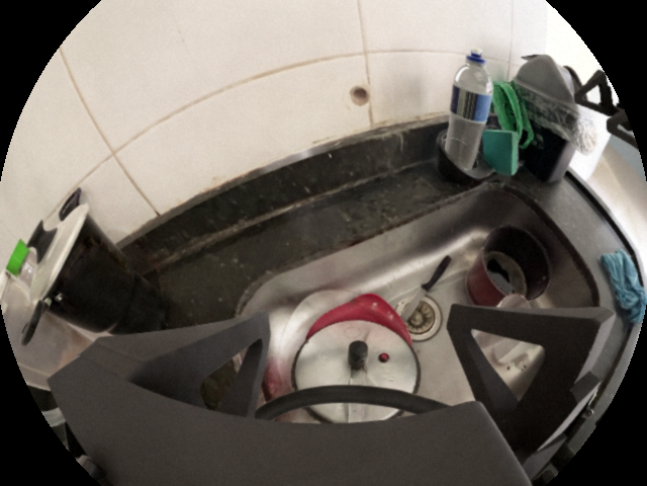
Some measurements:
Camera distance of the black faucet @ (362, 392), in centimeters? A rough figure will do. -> It's about 18cm away.
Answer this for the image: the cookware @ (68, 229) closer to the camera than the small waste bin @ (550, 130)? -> Yes.
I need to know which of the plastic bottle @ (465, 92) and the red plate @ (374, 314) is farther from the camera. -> That's the red plate.
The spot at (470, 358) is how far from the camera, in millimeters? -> 76mm.
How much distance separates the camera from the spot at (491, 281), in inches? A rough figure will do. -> That's 11in.
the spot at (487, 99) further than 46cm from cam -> No.
